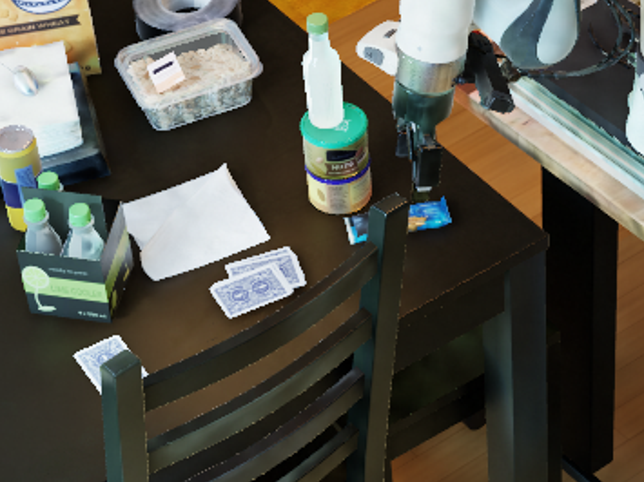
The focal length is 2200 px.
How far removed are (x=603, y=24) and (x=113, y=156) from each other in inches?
27.99

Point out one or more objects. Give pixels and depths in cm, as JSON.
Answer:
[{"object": "white folded paper", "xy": [224, 220], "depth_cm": 291.7}]

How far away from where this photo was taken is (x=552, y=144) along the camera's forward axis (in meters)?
3.020

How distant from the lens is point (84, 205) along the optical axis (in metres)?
2.716

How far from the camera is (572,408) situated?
3320 mm

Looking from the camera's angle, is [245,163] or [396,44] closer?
[396,44]

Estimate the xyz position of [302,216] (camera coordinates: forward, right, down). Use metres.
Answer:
(2.917, -0.026, -0.032)

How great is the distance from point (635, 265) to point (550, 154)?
89.3 cm

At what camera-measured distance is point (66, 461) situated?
2.632 meters

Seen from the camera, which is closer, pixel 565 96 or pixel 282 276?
pixel 282 276

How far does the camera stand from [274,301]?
2.803m

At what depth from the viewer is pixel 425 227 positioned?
287.4 centimetres

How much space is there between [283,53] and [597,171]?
19.87 inches

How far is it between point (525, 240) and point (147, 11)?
702mm

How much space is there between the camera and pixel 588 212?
3012 millimetres

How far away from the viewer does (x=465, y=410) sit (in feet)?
10.294

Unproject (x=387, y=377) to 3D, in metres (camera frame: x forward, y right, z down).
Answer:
(2.744, 0.081, 0.171)
